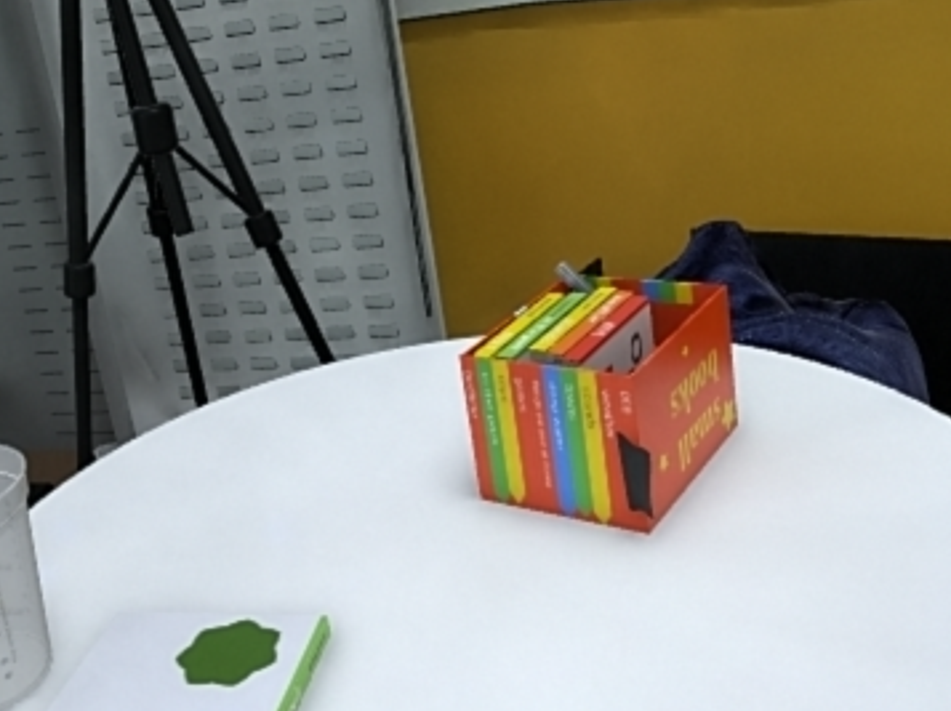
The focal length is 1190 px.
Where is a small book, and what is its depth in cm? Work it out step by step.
Location: (219, 693)
Edges: (61, 688), (303, 693)
Span in pixels = √((303 − 61)² + (693 − 688)²) = 242 px
Actual span ≈ 12.1 cm
Distance from the camera = focal length × actual span / span in pixels = 1190 × 12.1 / 242 = 59.5 cm
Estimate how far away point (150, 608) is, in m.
0.65
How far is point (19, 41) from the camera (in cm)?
188.2
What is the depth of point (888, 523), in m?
0.61
